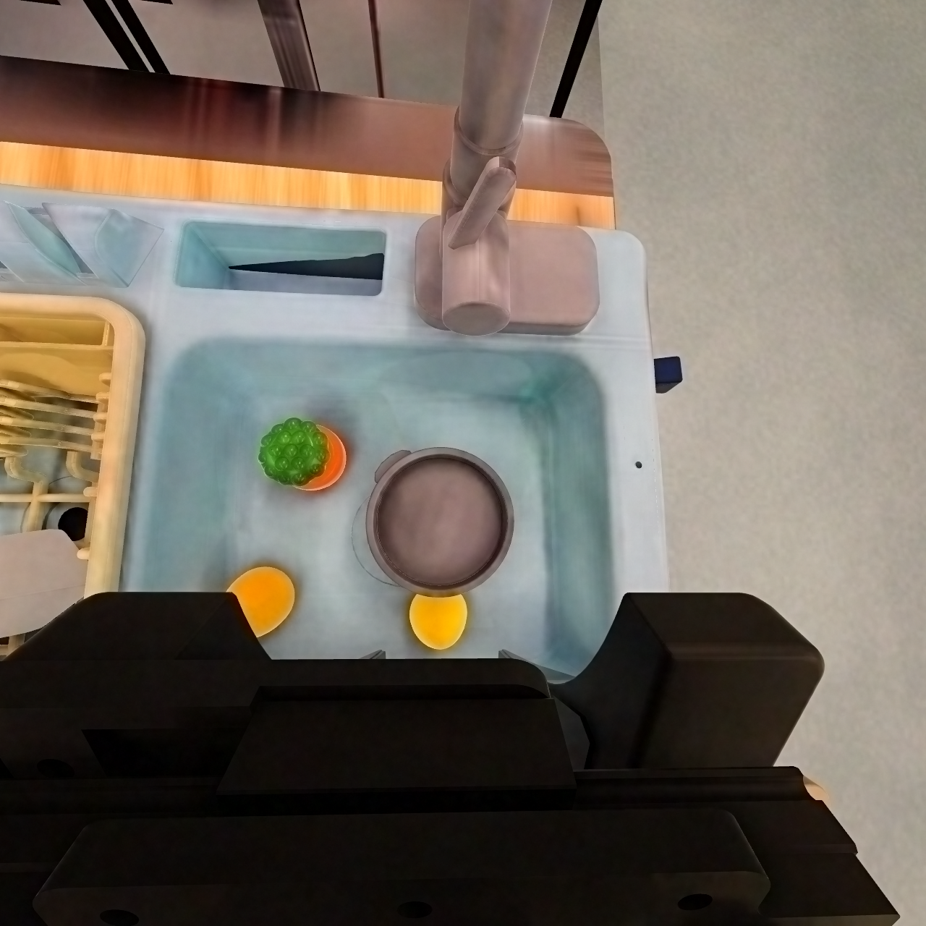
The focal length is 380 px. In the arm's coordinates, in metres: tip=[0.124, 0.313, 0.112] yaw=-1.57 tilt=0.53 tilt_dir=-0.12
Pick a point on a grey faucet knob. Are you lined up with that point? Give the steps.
Grey faucet knob: at (463, 289)
Going straight down, the gripper lands at: (439, 636)
Gap right in the image ≈ 0.003 m
Gap up in the image ≈ 0.134 m
Image right, in the arm's axes = (cos(yaw), sin(yaw)) = (cos(-1.57), sin(-1.57)) = (0.001, -1.000)
Image up, in the arm's axes = (-sin(yaw), cos(yaw)) = (1.000, 0.001)
Move = gap right · image right + gap up · image up = 0.003 · (0.001, -1.000) + 0.134 · (1.000, 0.001) = (0.134, -0.003) m
Goal = tip + move = (0.124, 0.313) + (0.134, -0.003) = (0.258, 0.310) m
Length of the move = √(0.134² + (-0.003)²) = 0.134 m
Lined up (within 0.02 m)? 0.134 ≥ 0.02, so no
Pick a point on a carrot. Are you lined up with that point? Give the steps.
Carrot: at (293, 447)
Going straight down, the gripper lands at: (439, 636)
Gap right in the image ≈ -0.072 m
Gap up in the image ≈ 0.088 m
Image right, in the arm's axes = (cos(yaw), sin(yaw)) = (cos(-1.57), sin(-1.57)) = (0.001, -1.000)
Image up, in the arm's axes = (-sin(yaw), cos(yaw)) = (1.000, 0.001)
Move = gap right · image right + gap up · image up = -0.072 · (0.001, -1.000) + 0.088 · (1.000, 0.001) = (0.088, 0.072) m
Goal = tip + move = (0.124, 0.313) + (0.088, 0.072) = (0.212, 0.385) m
Length of the move = √(0.088² + 0.072²) = 0.114 m
Lined up (within 0.02 m)? 0.114 ≥ 0.02, so no
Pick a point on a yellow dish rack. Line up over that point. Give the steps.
Yellow dish rack: at (66, 364)
Going straight down, the gripper lands at: (439, 636)
Gap right in the image ≈ -0.167 m
Gap up in the image ≈ 0.122 m
Image right, in the arm's axes = (cos(yaw), sin(yaw)) = (cos(-1.57), sin(-1.57)) = (0.001, -1.000)
Image up, in the arm's axes = (-sin(yaw), cos(yaw)) = (1.000, 0.001)
Move = gap right · image right + gap up · image up = -0.167 · (0.001, -1.000) + 0.122 · (1.000, 0.001) = (0.122, 0.167) m
Goal = tip + move = (0.124, 0.313) + (0.122, 0.167) = (0.246, 0.480) m
Length of the move = √(0.122² + 0.167²) = 0.207 m
Lined up already (within 0.02 m)? 0.207 ≥ 0.02, so no
